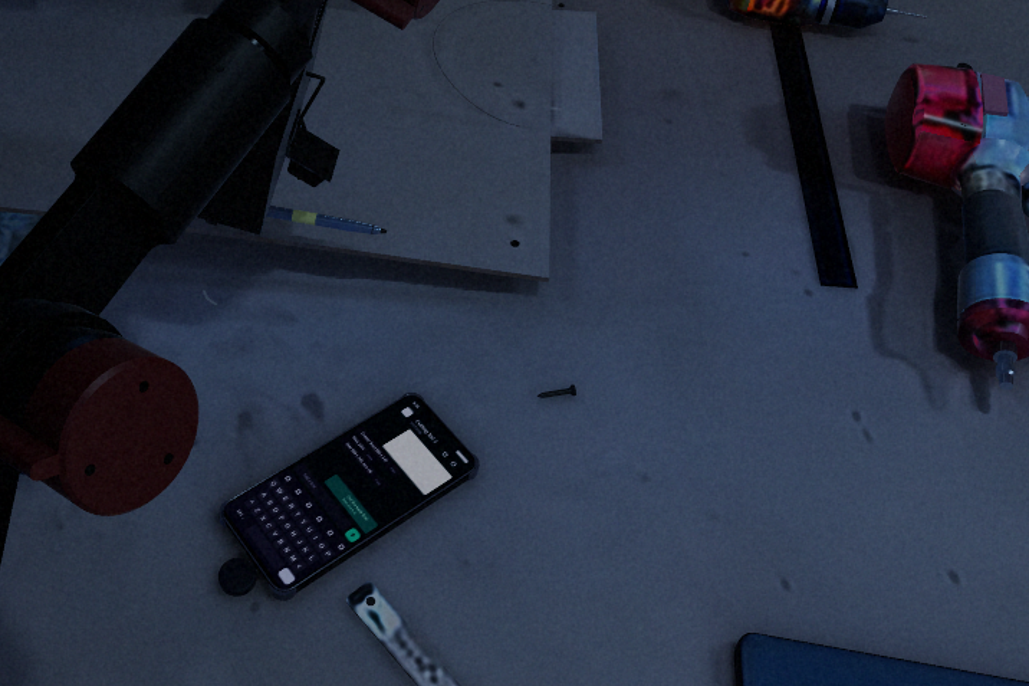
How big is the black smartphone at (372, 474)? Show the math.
Actual span ≈ 16.0 cm
Opposite edges: (247, 557), (446, 425)
Apparent span = √((446 − 247)² + (557 − 425)²) = 239 px
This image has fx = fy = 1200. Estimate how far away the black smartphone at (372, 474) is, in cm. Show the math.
Distance = focal length × actual span / apparent span = 1200 × 16.0 / 239 = 80.3 cm
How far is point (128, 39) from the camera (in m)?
1.028
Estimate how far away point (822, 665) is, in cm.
70.8
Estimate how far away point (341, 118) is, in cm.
98.5
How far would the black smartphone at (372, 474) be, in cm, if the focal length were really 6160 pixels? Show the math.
Distance = focal length × actual span / apparent span = 6160 × 16.0 / 239 = 412.4 cm
